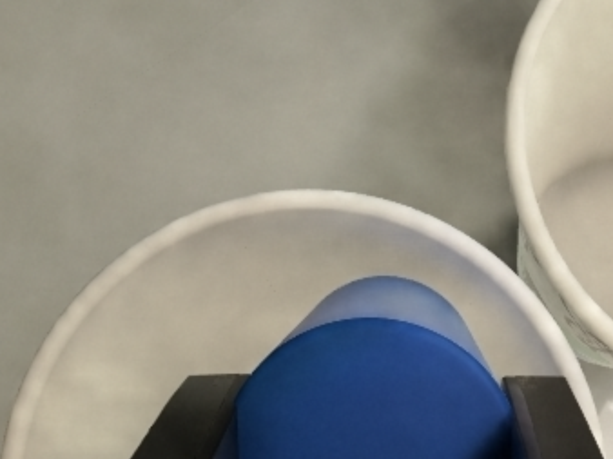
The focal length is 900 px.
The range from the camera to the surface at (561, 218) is 24.3 centimeters.
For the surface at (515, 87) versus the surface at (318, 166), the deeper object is the surface at (318, 166).
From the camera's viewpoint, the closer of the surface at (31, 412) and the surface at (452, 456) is the surface at (452, 456).
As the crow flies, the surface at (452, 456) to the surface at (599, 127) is 15.8 centimeters.
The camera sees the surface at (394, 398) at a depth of 8.5 centimeters.
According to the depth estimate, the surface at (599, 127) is 22.3 centimeters from the camera.
